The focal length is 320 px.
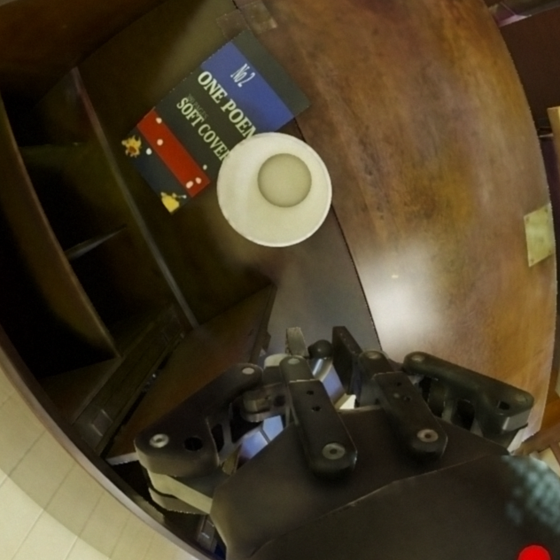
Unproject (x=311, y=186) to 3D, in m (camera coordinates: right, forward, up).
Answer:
(0.034, 0.330, 0.100)

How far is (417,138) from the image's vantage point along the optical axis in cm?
32.0

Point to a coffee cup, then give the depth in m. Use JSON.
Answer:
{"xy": [266, 191], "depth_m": 0.339}

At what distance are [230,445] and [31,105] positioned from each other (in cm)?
50.3

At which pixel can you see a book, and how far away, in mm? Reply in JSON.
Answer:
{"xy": [237, 82], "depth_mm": 274}

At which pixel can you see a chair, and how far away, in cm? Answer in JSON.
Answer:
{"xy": [499, 10], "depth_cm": 36.9}

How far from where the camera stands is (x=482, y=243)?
36.3cm

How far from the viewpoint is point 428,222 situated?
1.158 ft

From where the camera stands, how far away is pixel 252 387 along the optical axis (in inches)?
4.37

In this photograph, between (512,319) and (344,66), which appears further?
(512,319)

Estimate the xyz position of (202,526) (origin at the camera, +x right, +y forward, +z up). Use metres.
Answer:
(-0.088, 0.291, -0.296)

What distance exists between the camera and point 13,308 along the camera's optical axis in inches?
11.35

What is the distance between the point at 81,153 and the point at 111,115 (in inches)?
2.67

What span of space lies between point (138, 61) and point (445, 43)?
1.234 feet

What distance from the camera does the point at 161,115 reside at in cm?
29.3

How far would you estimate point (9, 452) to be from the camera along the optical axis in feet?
0.724

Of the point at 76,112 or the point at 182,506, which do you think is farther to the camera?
the point at 76,112

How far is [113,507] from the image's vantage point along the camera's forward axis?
0.702 ft

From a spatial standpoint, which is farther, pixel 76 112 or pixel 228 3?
pixel 76 112

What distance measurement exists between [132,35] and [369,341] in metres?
0.502
